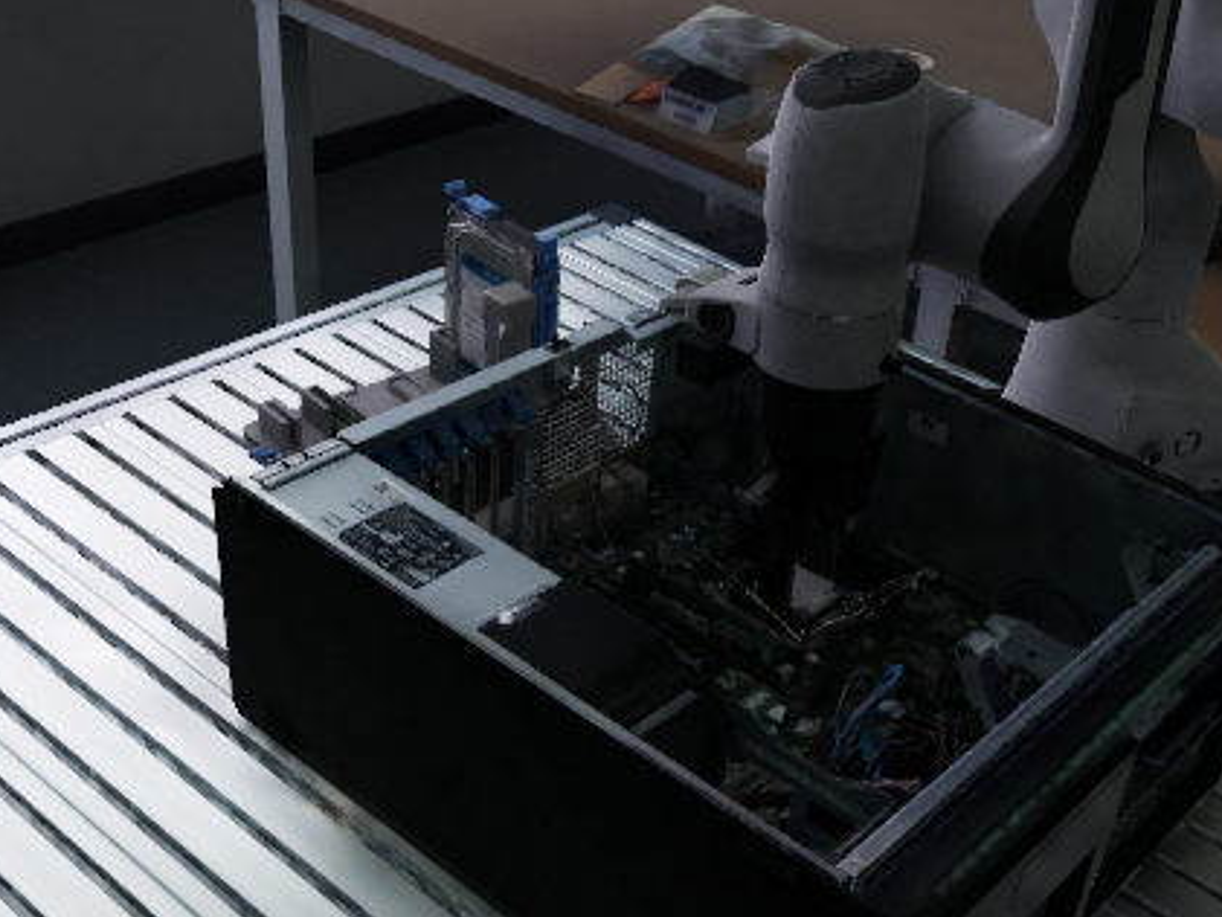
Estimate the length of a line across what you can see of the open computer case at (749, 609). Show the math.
Physical size ≈ 49.6 cm
Endpoints: (453, 383), (1117, 890)
Apparent size = √((1117 - 453)² + (890 - 383)²) = 835 px
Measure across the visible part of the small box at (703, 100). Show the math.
Physical size ≈ 11.2 cm
Endpoints: (664, 87), (748, 117)
Apparent size = √((748 - 664)² + (117 - 87)²) = 89 px
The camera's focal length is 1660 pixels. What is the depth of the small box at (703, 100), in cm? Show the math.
Depth = focal length · physical size / apparent size = 1660 · 11.2 / 89 = 208.9 cm
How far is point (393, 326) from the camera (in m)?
1.41
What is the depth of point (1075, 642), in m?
1.08
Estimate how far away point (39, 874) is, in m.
0.89
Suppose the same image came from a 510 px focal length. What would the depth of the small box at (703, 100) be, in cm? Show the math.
Depth = focal length · physical size / apparent size = 510 · 11.2 / 89 = 64.2 cm
